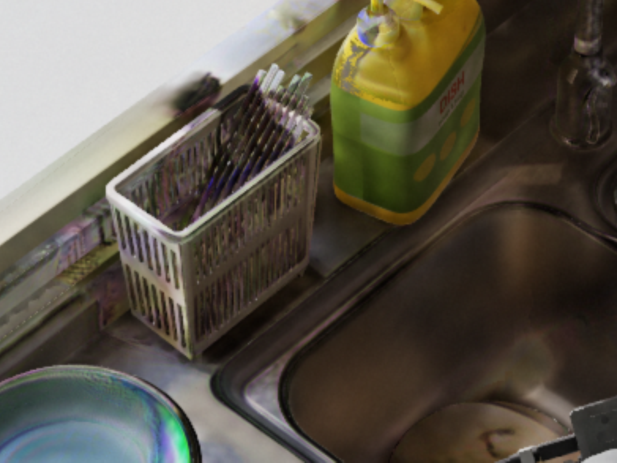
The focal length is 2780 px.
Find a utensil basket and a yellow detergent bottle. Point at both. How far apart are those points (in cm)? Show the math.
Utensil basket: at (259, 267), depth: about 225.5 cm
Yellow detergent bottle: at (433, 105), depth: about 227.9 cm
Offset in the image plane: about 19.3 cm
Depth offset = 227.9 - 225.5 = 2.4 cm
Total distance = sqrt(offset in the image plane^2 + depth offset^2) = sqrt(19.3^2 + 2.4^2) = 19.4 cm
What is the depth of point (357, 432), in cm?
239.8
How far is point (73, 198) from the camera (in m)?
2.202
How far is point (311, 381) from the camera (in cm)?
230.0
